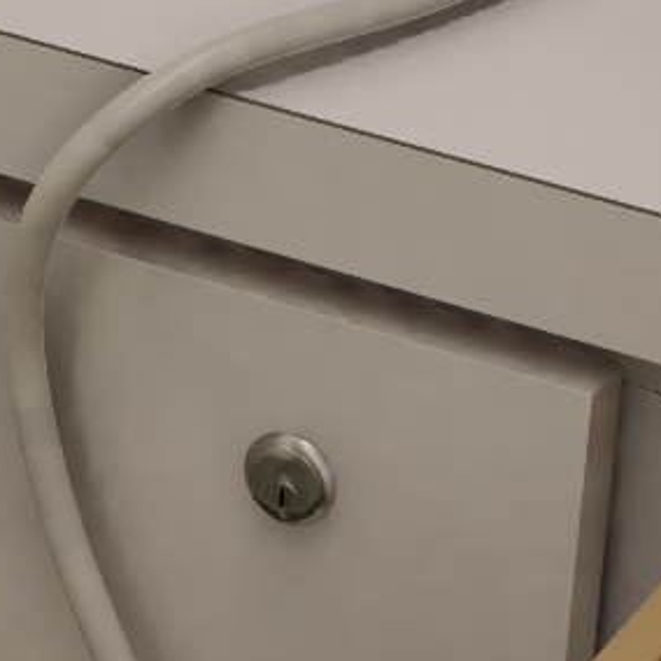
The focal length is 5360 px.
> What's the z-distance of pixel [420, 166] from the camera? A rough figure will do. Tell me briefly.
Roughly 1.2 m from the viewpoint.
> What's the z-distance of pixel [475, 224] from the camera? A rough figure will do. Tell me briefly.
Roughly 1.2 m from the viewpoint.
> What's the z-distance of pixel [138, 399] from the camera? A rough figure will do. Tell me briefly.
Roughly 1.3 m from the viewpoint.
